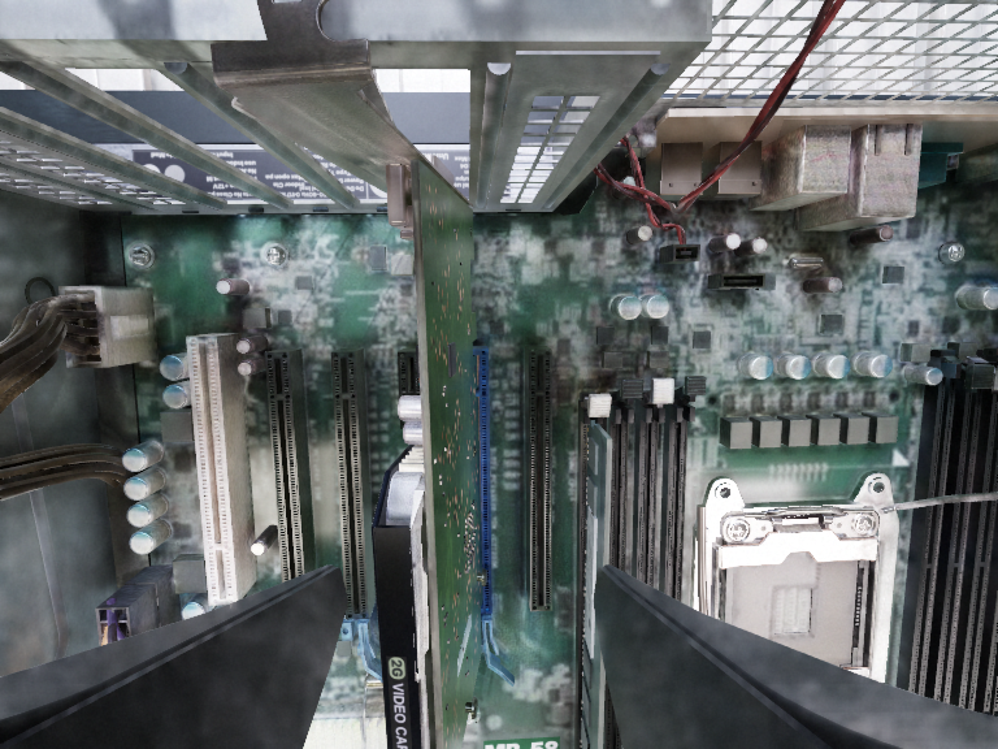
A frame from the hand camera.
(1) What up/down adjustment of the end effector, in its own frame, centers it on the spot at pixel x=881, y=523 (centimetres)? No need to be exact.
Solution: 5 cm down
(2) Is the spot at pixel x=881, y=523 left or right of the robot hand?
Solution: Right
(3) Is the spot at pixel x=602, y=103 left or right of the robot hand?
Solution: Right
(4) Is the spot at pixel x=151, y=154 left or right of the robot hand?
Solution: Left
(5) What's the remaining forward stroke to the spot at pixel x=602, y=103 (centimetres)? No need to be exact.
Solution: 2 cm
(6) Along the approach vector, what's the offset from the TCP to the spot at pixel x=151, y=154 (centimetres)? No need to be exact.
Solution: 11 cm
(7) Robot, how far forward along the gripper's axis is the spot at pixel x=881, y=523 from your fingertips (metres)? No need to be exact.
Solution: 0.06 m
